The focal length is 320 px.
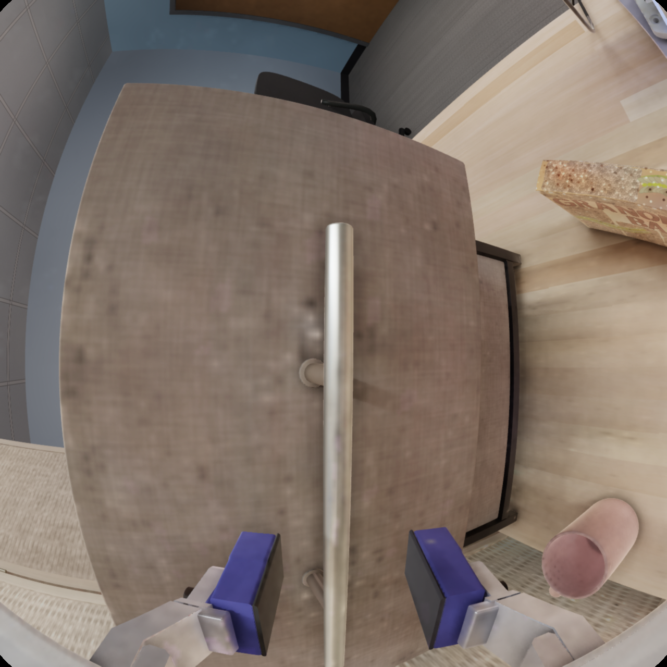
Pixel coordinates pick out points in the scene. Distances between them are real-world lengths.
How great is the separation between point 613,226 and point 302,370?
13.48 inches

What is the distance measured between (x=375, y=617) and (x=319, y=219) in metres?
0.21

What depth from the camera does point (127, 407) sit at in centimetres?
9.3

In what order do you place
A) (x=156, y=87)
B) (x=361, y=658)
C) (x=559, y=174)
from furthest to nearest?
(x=559, y=174) > (x=361, y=658) > (x=156, y=87)

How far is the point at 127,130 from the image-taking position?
94 mm

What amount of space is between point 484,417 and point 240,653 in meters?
0.33

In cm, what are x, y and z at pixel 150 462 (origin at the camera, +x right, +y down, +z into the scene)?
(-6.6, 4.6, 9.5)

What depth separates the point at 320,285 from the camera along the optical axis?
0.412 feet

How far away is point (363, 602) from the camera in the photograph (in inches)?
4.92

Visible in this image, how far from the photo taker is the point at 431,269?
15.0cm

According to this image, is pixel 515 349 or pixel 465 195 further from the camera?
pixel 515 349

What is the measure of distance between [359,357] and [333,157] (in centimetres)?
9.1

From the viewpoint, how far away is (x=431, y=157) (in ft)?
0.52

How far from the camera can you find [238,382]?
0.11 m

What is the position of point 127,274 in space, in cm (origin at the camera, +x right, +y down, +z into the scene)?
(-7.3, -2.1, 9.6)

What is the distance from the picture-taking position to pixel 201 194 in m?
0.11

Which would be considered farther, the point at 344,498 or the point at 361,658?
the point at 361,658
